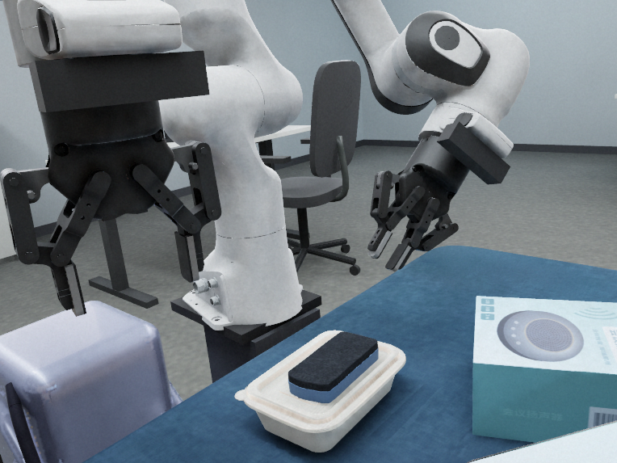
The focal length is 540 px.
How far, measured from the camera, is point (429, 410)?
61.4cm

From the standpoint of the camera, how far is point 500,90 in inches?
26.92

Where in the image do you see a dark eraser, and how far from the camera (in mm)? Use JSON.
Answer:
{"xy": [321, 365], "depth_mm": 591}

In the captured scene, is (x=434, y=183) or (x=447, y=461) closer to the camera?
(x=447, y=461)

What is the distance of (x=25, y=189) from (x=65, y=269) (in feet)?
0.191

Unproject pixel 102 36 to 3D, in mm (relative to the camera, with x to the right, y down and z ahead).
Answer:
(-104, -98, 271)

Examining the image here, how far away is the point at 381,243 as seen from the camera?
0.668 meters

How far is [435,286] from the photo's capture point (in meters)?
0.939

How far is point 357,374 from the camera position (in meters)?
0.600

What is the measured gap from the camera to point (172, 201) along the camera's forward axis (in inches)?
15.03

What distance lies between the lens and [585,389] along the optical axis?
20.24 inches

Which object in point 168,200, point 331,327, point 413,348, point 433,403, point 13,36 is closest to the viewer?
point 13,36

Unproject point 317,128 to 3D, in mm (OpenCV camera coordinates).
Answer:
(44, -488, 2530)

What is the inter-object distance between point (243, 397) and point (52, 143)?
0.355 m

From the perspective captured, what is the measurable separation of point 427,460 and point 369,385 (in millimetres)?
95

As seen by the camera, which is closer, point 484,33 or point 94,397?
point 484,33

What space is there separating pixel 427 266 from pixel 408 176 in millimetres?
392

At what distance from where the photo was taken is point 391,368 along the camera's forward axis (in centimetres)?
61.8
